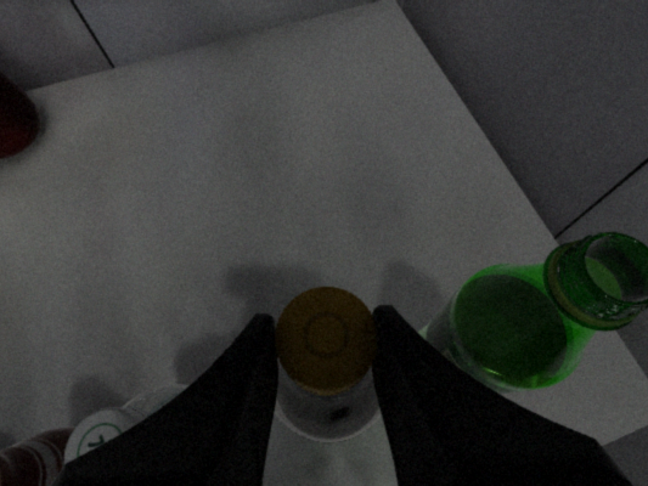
From this vantage point, how far off is the spot at x=214, y=220 in centimeters? Round it.
=> About 40 cm
Which sits in front relative to the camera, the spot at x=533, y=391 or the green soda bottle located at x=561, y=317?
=> The green soda bottle located at x=561, y=317
Between the yellow-capped bottle located at x=316, y=332 and the green soda bottle located at x=561, y=317, what's the distance in centimeters? Round it.
=> About 9 cm
Guess how far the yellow-capped bottle located at x=316, y=332 is from the lens. Measure in centimeters. Round it.
=> About 11 cm
am i right that the spot at x=379, y=455 is further from camera than the spot at x=110, y=29
Yes or no?
=> No
Give the depth of the spot at x=243, y=371 relative to the camera. Measure in centimeters. Round it.
=> About 8 cm
I want to know how far the spot at x=379, y=455 is from the spot at x=231, y=27. Measure in centimeters. Round it.
=> About 52 cm
What's the length of the vector from the spot at x=243, y=371 to the spot at x=110, y=29 in centimeters? Round it.
=> About 52 cm
